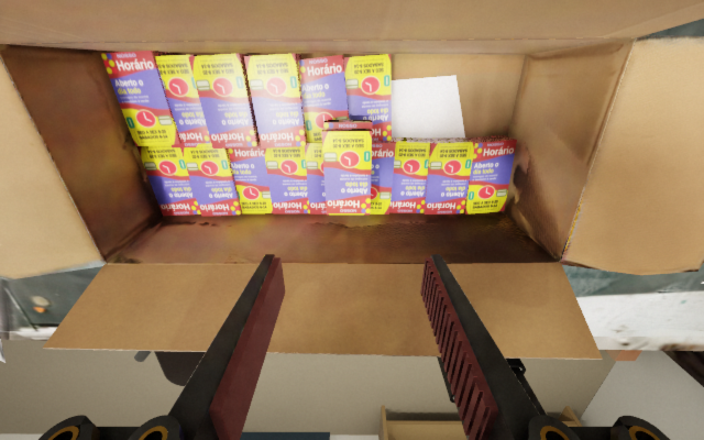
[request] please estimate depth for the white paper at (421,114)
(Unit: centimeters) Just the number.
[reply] 34.4
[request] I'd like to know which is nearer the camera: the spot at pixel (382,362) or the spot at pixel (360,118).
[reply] spot at pixel (360,118)
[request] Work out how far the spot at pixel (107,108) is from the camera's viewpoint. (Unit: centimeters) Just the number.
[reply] 28.8
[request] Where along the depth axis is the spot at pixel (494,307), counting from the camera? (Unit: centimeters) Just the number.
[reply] 25.2
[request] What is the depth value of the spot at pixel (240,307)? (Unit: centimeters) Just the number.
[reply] 10.4
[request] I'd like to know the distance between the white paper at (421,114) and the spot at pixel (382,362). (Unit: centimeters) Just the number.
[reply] 182.7
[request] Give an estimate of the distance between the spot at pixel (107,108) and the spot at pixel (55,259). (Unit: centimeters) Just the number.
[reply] 15.2
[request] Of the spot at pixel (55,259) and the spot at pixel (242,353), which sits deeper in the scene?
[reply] spot at pixel (55,259)
